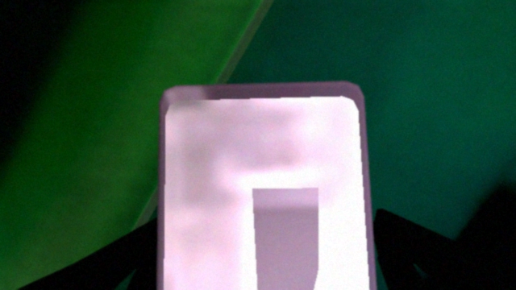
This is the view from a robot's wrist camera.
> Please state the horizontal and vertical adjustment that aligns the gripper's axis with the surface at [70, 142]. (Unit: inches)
To line the gripper up with the surface at [70, 142] in its own frame, it should move 7.9 in to the left and 0.7 in down.
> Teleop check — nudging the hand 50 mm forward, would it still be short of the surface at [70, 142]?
yes
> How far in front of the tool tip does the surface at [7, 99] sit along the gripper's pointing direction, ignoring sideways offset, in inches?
Still 5.5 in.
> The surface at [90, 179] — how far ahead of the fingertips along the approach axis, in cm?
That'd be 11.5 cm.
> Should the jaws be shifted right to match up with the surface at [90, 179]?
no
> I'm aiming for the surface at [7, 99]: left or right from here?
Left, judging by the image.
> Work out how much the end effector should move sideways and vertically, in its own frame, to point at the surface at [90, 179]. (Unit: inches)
In the end effector's frame, pointing the fingers straight at the surface at [90, 179] calls for a shift of 7.2 in to the left and 2.2 in down.
